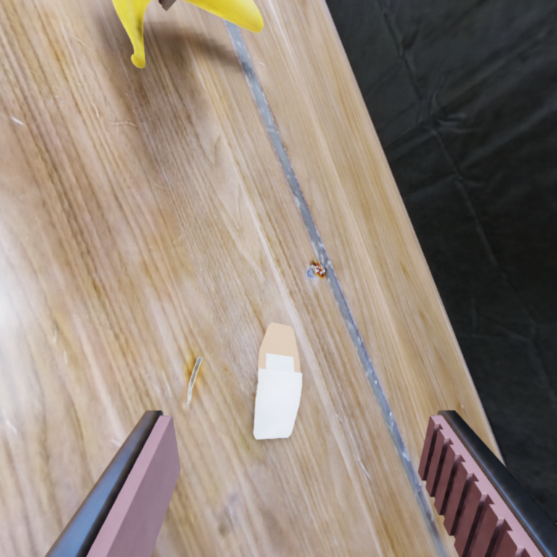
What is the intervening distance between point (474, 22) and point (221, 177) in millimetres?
461

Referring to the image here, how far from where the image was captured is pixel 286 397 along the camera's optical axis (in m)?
0.26

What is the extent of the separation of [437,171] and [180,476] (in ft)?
1.92

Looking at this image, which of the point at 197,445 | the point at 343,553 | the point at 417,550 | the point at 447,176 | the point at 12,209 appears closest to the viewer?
the point at 12,209

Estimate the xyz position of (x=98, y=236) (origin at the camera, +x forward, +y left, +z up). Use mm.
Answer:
(206, 134, 31)

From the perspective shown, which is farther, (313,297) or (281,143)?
(281,143)

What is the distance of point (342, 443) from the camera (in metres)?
0.30

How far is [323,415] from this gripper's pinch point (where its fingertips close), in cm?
23.8

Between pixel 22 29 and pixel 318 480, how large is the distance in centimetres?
45.1

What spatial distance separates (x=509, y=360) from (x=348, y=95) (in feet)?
1.84

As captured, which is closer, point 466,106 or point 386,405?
point 386,405

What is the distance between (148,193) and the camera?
0.23 meters

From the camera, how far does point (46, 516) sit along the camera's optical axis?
157 millimetres

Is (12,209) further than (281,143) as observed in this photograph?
No

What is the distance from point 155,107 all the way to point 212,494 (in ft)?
1.09

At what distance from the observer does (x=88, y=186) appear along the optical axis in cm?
20.9

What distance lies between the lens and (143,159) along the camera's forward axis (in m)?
0.24

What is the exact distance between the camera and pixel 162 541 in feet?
0.61

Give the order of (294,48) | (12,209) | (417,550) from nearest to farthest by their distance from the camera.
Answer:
(12,209), (417,550), (294,48)

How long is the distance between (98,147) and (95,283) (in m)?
0.11

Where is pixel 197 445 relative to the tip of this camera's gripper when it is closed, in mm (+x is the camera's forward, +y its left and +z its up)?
(133, 68, -87)

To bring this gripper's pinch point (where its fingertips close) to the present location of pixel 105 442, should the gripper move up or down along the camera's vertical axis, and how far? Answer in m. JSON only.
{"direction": "down", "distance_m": 0.066}

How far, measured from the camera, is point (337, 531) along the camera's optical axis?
10.51 inches

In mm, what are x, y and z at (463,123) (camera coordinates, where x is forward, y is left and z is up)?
(454, -303, 255)

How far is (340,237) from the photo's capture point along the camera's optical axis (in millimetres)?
376

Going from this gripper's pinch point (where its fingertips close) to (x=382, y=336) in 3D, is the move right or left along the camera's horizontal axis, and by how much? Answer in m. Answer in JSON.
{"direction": "right", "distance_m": 0.137}

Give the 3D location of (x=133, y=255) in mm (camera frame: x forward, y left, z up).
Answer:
(217, 114, 18)
